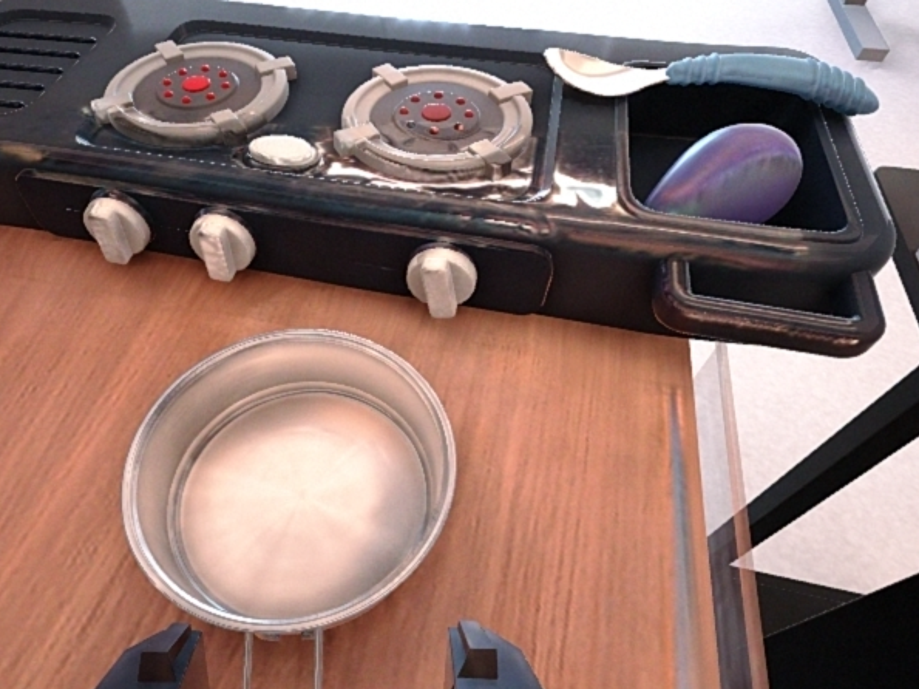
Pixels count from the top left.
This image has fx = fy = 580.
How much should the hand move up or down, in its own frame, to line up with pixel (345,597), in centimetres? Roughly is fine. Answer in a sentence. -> The up/down offset of pixel (345,597) from the tool axis, in the tool frame, is 4 centimeters down.
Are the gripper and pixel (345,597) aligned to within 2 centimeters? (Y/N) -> N
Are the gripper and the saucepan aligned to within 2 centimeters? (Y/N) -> N
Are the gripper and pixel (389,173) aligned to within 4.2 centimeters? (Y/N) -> N
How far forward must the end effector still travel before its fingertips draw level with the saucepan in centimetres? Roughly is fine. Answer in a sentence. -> Only counting the approach direction, the saucepan is forward of the fingertip plane by 8 centimeters.
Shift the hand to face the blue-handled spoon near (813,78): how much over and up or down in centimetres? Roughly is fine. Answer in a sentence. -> The in-plane displacement between the gripper axis and the blue-handled spoon amounts to 18 centimeters to the right and 12 centimeters up.
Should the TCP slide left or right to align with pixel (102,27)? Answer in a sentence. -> Relative to the end effector, pixel (102,27) falls on the left.
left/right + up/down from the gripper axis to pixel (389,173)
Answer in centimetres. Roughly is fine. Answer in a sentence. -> In the gripper frame, pointing the fingers straight at pixel (389,173) calls for a shift of 1 centimeter to the right and 8 centimeters up.
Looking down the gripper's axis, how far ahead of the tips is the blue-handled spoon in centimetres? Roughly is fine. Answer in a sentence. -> Along the tool axis, the blue-handled spoon sits beyond the tool tip by 18 centimeters.
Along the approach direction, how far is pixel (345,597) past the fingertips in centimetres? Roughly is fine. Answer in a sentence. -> Projected onto the approach axis, the distance from the fingertips to pixel (345,597) comes to 6 centimeters.
